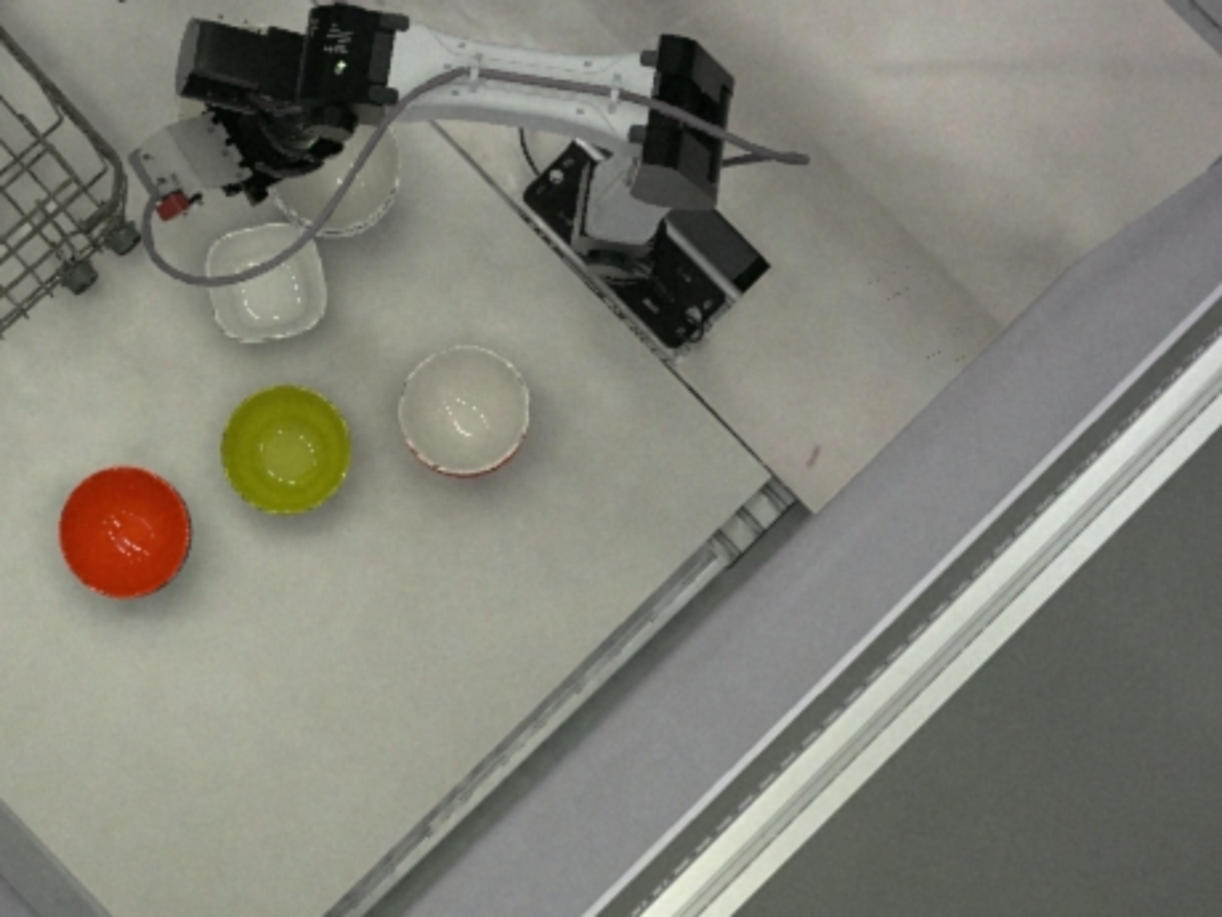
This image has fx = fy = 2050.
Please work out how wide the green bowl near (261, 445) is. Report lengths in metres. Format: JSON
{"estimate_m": 0.11}
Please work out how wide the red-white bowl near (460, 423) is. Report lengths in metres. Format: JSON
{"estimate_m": 0.11}
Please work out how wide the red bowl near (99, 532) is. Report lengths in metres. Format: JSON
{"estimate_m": 0.11}
